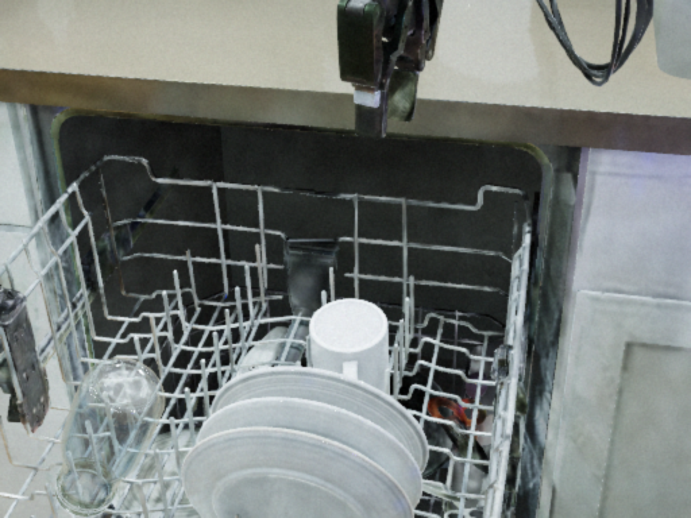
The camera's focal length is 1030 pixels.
which nearer the dishwasher rack @ (317,258) vs the glass jar @ (92,455) ... The glass jar
the spot at pixel (366,363) distance from lens ... 1.055 m
the spot at pixel (589,511) camera distance ... 1.248 m
estimated depth of the spot at pixel (249,455) ... 0.817 m
foreground pick, the spot at pixel (602,324) vs the spot at pixel (273,429) ... The spot at pixel (273,429)
the spot at pixel (603,368) depth estimate ... 1.133 m
the spot at pixel (72,154) observed depth ... 1.211 m
